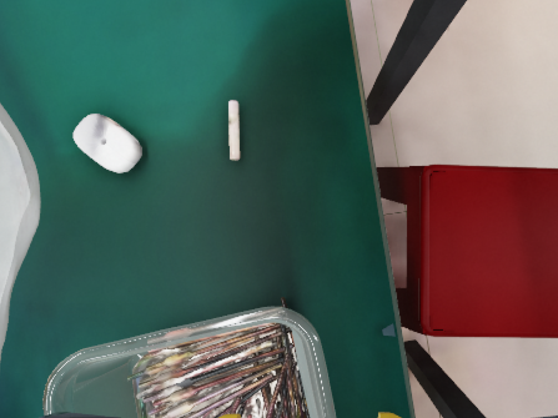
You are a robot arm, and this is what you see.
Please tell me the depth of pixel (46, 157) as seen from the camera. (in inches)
8.5 in
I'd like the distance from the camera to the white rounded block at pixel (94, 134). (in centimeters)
20.3 cm
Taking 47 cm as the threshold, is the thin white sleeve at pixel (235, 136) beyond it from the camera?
No
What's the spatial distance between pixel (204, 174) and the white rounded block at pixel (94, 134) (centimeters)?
5.8 cm
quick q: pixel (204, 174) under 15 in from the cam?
Yes
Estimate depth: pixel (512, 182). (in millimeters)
451 mm
